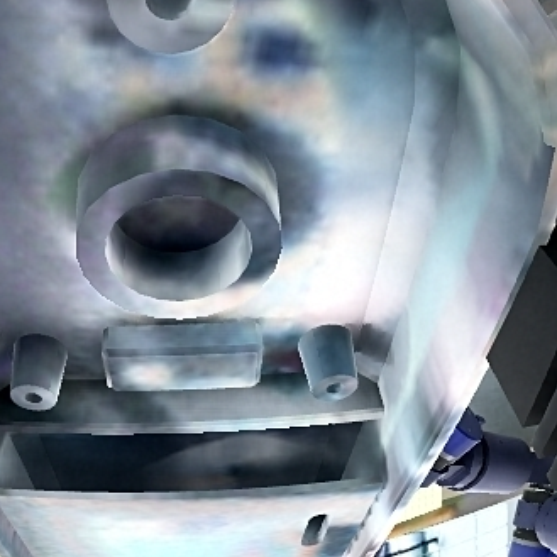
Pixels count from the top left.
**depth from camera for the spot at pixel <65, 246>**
7.6 cm.

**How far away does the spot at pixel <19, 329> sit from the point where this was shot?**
8.6 cm.

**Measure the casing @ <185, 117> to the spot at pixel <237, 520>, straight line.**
6.6 cm.

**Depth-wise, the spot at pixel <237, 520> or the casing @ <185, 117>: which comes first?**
The casing @ <185, 117>.

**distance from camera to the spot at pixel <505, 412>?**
144.3 cm.

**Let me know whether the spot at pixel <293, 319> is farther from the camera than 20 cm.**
No.

